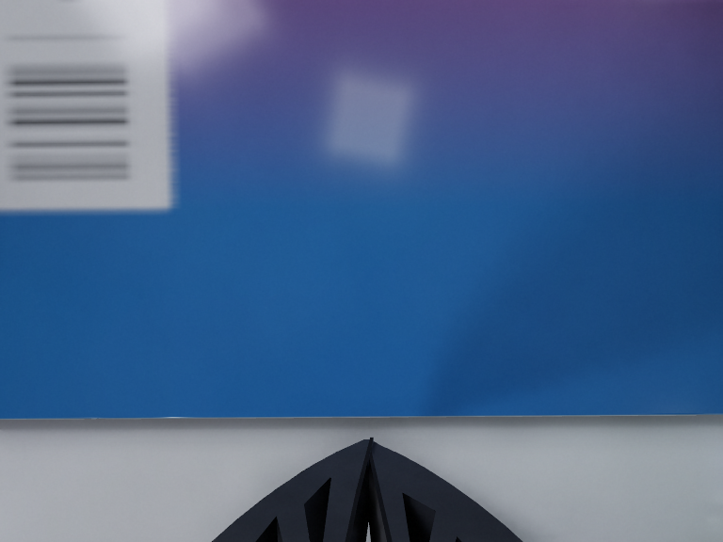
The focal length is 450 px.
(1) The spot at x=286, y=500 or the spot at x=579, y=380, which one's closer?
Solution: The spot at x=286, y=500.
(2) please estimate depth for the spot at x=356, y=365
Solution: Roughly 0.097 m.
(3) How far apart, point to point, are the spot at x=286, y=500 and the spot at x=210, y=62?
Solution: Roughly 0.087 m.
(4) Depth to the spot at x=185, y=149, please.
Solution: Roughly 0.096 m.
(5) how far the spot at x=185, y=149 from the spot at x=625, y=266
Solution: Roughly 0.098 m.
